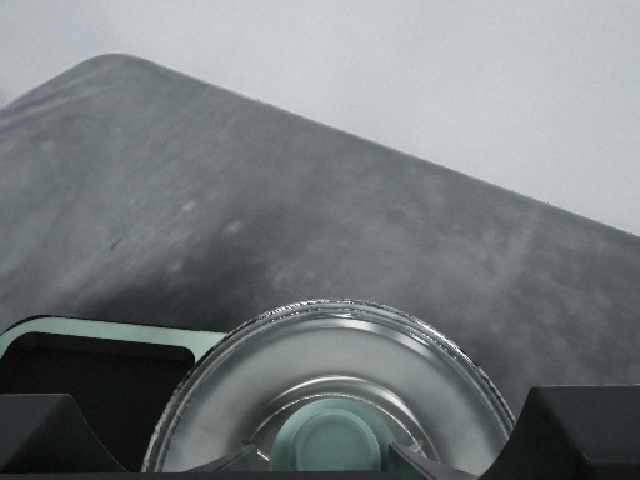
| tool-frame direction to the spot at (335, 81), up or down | up |
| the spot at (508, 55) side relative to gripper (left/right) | right |
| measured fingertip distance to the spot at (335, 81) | 42.6 centimeters |
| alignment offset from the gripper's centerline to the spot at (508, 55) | right 15.9 centimeters, up 13.5 centimeters |
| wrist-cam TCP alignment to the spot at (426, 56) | right 9.8 centimeters, up 13.4 centimeters |
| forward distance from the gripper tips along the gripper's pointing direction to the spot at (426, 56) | 33.5 centimeters |
